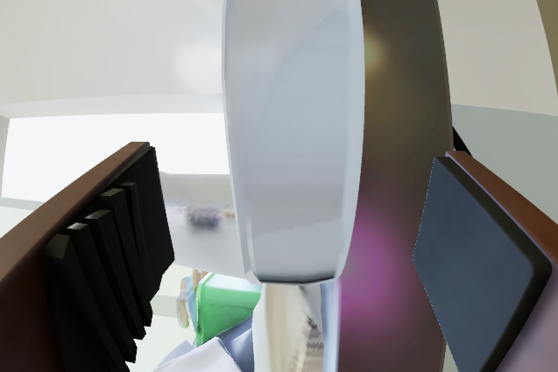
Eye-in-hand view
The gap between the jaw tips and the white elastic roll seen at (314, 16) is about 0.046 metres.
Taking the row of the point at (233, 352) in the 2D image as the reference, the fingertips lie above it.
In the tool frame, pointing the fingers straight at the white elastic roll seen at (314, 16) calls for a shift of 0.004 metres to the right and 0.038 metres up.
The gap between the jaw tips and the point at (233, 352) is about 0.307 metres.
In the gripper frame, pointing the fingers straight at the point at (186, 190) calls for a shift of 0.088 metres to the left and 0.083 metres down.
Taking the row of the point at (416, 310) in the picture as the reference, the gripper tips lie above it.
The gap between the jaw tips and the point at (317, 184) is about 0.017 metres.
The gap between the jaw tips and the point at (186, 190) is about 0.210 metres.
